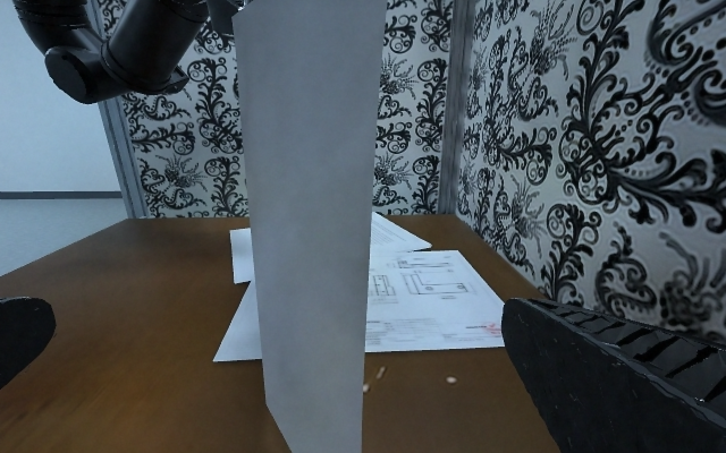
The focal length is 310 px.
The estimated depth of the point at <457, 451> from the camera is 7.8 inches.
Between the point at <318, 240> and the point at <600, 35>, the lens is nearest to the point at <318, 240>.
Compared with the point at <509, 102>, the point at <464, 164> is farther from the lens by 8.6 inches.
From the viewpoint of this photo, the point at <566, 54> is 12.3 inches away.
